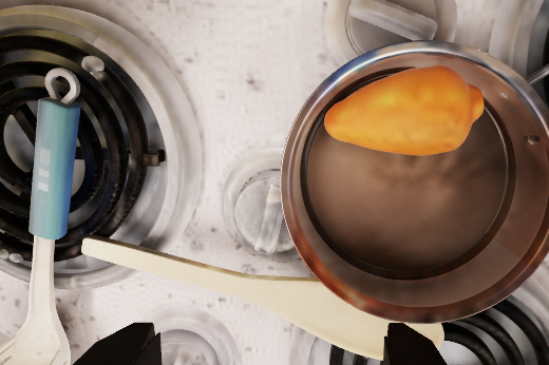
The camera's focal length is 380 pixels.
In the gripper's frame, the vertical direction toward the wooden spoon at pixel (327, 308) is down.
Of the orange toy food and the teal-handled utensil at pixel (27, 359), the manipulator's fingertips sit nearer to the orange toy food.
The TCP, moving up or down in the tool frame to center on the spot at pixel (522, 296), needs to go 3.0 cm down.
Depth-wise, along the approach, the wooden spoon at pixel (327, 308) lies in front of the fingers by 5.6 cm.
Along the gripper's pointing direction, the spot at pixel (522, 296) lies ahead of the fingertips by 5.7 cm.
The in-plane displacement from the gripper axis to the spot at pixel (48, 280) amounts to 10.7 cm left and 2.7 cm down.
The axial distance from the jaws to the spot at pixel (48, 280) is 6.5 cm.
